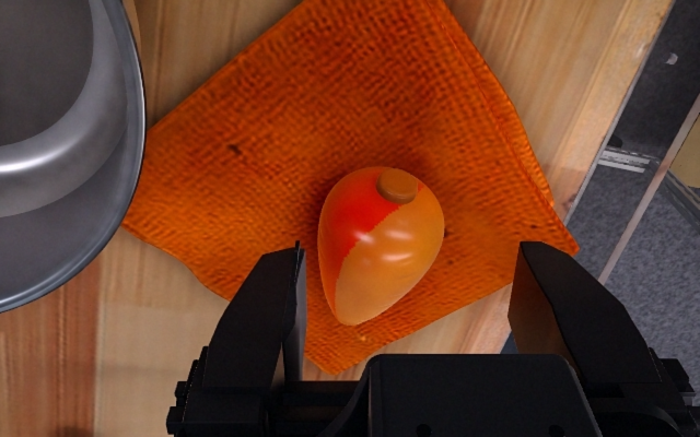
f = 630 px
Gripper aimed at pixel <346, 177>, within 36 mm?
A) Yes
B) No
A
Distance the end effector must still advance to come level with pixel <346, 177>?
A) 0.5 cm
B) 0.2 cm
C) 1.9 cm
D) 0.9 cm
C
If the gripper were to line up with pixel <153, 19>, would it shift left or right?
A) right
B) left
B
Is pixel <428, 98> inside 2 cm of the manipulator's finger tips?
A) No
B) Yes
A
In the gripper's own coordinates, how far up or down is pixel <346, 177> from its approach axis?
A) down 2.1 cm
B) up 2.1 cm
B
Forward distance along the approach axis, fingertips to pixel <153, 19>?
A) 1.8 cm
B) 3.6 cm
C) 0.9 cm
B
